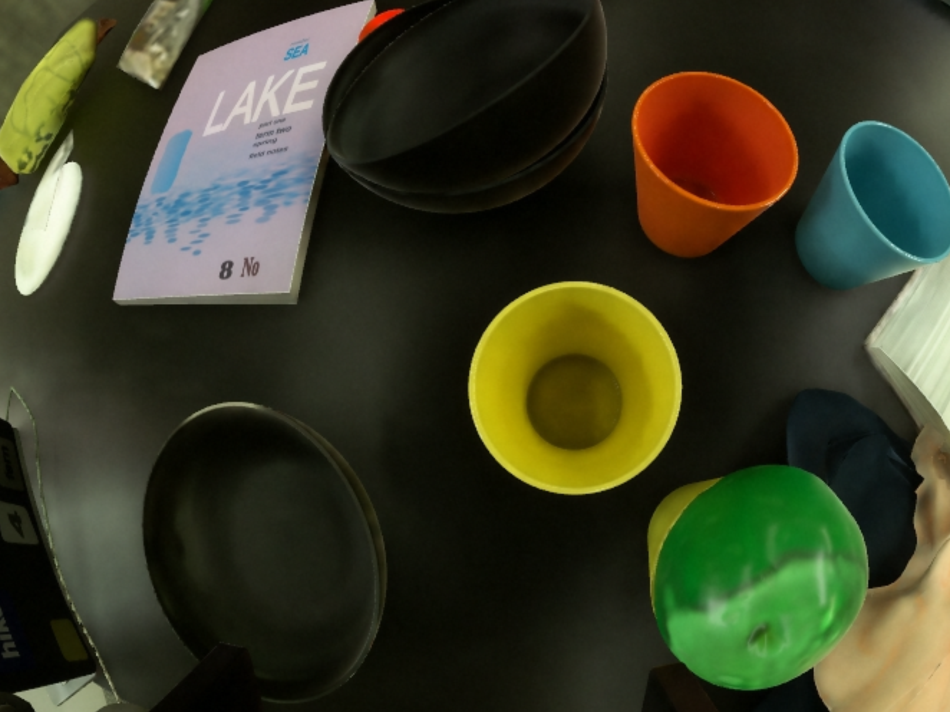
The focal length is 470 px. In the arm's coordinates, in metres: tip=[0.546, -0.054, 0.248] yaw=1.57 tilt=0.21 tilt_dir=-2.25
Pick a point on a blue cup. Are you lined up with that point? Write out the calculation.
Blue cup: pixel (909, 211)
Spot straight below the gripper: (520, 541)
Offset right in the picture ≈ 0.229 m
Offset up in the picture ≈ 0.170 m
Picture right, in the arm's axes = (cos(yaw), sin(yaw)) = (cos(1.57), sin(1.57)) = (0.001, 1.000)
Picture up, in the arm's axes = (-sin(yaw), cos(yaw)) = (-1.000, 0.001)
Move = offset right * picture right + offset up * picture up = 0.229 * (0.001, 1.000) + 0.170 * (-1.000, 0.001) = (-0.170, 0.229) m
Target = tip + move = (0.546, -0.054) + (-0.170, 0.229) = (0.376, 0.175) m
Length of the move = sqrt((-0.170)^2 + 0.229^2) = 0.285 m
Lined up (within 0.02 m)? 0.285 >= 0.02, so no
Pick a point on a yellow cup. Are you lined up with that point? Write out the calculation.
Yellow cup: pixel (557, 399)
Spot straight below the gripper: (520, 541)
Offset right in the picture ≈ 0.020 m
Offset up in the picture ≈ 0.077 m
Picture right, in the arm's axes = (cos(yaw), sin(yaw)) = (cos(1.57), sin(1.57)) = (0.001, 1.000)
Picture up, in the arm's axes = (-sin(yaw), cos(yaw)) = (-1.000, 0.001)
Move = offset right * picture right + offset up * picture up = 0.020 * (0.001, 1.000) + 0.077 * (-1.000, 0.001) = (-0.077, 0.020) m
Target = tip + move = (0.546, -0.054) + (-0.077, 0.020) = (0.469, -0.034) m
Length of the move = sqrt((-0.077)^2 + 0.020^2) = 0.080 m
Lined up (within 0.02 m)? 0.080 >= 0.02, so no
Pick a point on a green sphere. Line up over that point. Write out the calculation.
Green sphere: pixel (751, 625)
Spot straight below the gripper: (520, 541)
Offset right in the picture ≈ 0.080 m
Offset up in the picture ≈ 0.002 m
Picture right, in the arm's axes = (cos(yaw), sin(yaw)) = (cos(1.57), sin(1.57)) = (0.001, 1.000)
Picture up, in the arm's axes = (-sin(yaw), cos(yaw)) = (-1.000, 0.001)
Move = offset right * picture right + offset up * picture up = 0.080 * (0.001, 1.000) + 0.002 * (-1.000, 0.001) = (-0.002, 0.080) m
Target = tip + move = (0.546, -0.054) + (-0.002, 0.080) = (0.544, 0.026) m
Length of the move = sqrt((-0.002)^2 + 0.080^2) = 0.080 m
Lined up already (within 0.02 m)? 0.080 >= 0.02, so no
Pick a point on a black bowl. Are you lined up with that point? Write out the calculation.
Black bowl: pixel (507, 101)
Spot straight below the gripper: (520, 541)
Offset right in the picture ≈ 0.008 m (measured in the arm's xy plane; from this camera angle, the point appears left of the landing spot)
Offset up in the picture ≈ 0.182 m
Picture right, in the arm's axes = (cos(yaw), sin(yaw)) = (cos(1.57), sin(1.57)) = (0.001, 1.000)
Picture up, in the arm's axes = (-sin(yaw), cos(yaw)) = (-1.000, 0.001)
Move = offset right * picture right + offset up * picture up = 0.008 * (0.001, 1.000) + 0.182 * (-1.000, 0.001) = (-0.182, 0.008) m
Target = tip + move = (0.546, -0.054) + (-0.182, 0.008) = (0.364, -0.046) m
Length of the move = sqrt((-0.182)^2 + 0.008^2) = 0.182 m
Lined up (within 0.02 m)? 0.182 >= 0.02, so no
